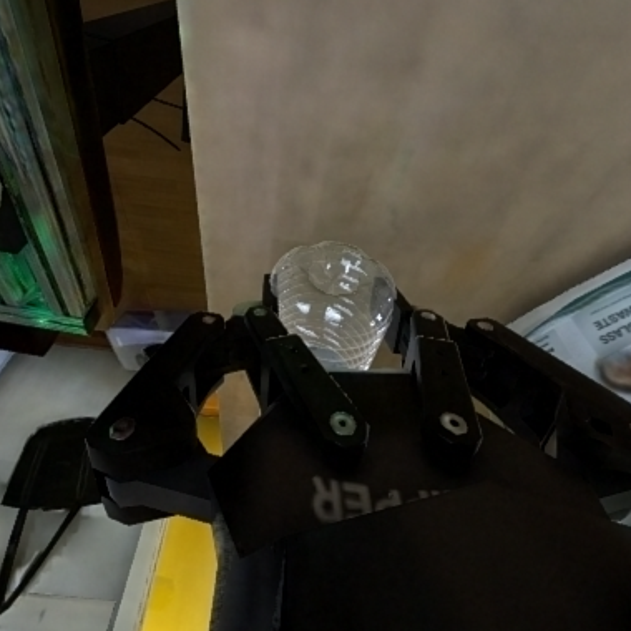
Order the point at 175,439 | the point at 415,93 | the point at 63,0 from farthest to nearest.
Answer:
the point at 63,0, the point at 415,93, the point at 175,439

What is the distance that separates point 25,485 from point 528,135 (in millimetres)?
2011

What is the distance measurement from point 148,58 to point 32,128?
0.988 ft

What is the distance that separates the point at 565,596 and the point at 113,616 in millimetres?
1887

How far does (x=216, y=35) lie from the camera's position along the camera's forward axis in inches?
4.22

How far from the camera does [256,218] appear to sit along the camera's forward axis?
177 millimetres

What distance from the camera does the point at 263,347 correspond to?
10.4 cm

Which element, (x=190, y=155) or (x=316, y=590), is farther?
(x=190, y=155)

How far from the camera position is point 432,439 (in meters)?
0.081

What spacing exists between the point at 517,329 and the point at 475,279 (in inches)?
1.90

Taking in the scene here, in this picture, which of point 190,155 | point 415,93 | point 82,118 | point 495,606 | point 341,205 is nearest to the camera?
point 495,606

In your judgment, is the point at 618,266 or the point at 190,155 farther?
the point at 190,155

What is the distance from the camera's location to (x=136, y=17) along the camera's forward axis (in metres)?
0.388

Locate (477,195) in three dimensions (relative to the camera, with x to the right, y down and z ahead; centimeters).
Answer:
(8.0, -6.7, 17.2)

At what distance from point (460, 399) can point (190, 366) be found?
7.4 centimetres

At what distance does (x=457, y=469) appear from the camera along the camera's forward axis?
0.260 feet

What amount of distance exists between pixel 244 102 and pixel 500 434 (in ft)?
0.493

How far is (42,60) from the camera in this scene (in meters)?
0.193

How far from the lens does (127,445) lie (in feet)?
0.226

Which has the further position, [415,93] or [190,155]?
[190,155]

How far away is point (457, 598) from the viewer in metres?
0.041

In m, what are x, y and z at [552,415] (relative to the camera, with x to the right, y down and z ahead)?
(0.071, 0.028, 0.118)

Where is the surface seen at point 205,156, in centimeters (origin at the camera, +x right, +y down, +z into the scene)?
(-5.8, -8.2, 14.6)
